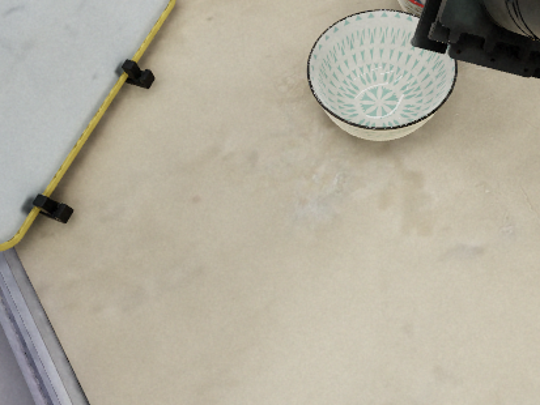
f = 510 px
What depth does the camera see the pale green patterned bowl at pixel x=388, y=82 at?
a. 306 millimetres
b. 444 millimetres
b
What depth does the camera see the spot at x=119, y=369 at?
a. 1629 millimetres
b. 191 millimetres
c. 797 millimetres
d. 390 millimetres
d
What depth does the camera see the spot at x=106, y=167 at?
a. 2167 millimetres
b. 1006 millimetres
c. 4670 millimetres
d. 467 millimetres
d
What depth does the camera see the spot at x=183, y=261 at?
a. 913 millimetres
b. 617 millimetres
c. 282 millimetres
d. 417 millimetres
d
What depth does the camera see the spot at x=357, y=92 at?
a. 968 millimetres
b. 445 millimetres
b
What depth does the camera see the spot at x=492, y=242 at?
a. 834 millimetres
b. 383 millimetres
c. 1814 millimetres
b
From this vantage point, how far off is the spot at x=487, y=129?
a. 424 millimetres
b. 2004 millimetres
c. 921 millimetres
a
